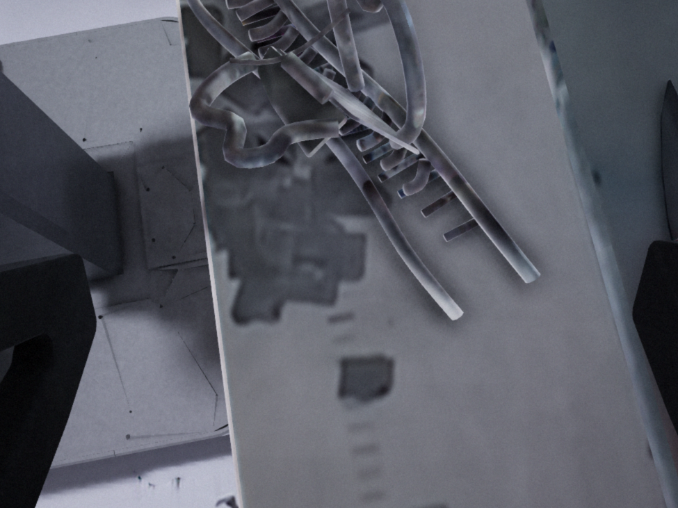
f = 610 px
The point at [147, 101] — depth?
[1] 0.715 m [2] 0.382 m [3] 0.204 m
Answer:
[1] 0.715 m
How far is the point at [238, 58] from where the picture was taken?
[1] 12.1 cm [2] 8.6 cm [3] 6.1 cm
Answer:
[1] 12.1 cm
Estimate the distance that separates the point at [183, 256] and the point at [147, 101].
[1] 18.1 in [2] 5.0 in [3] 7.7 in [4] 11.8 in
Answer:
[3] 7.7 in
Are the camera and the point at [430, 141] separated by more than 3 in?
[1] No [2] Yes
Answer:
[2] Yes
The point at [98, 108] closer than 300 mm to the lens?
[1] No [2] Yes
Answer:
[1] No
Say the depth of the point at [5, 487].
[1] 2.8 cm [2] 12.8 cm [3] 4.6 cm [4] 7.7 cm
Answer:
[4] 7.7 cm
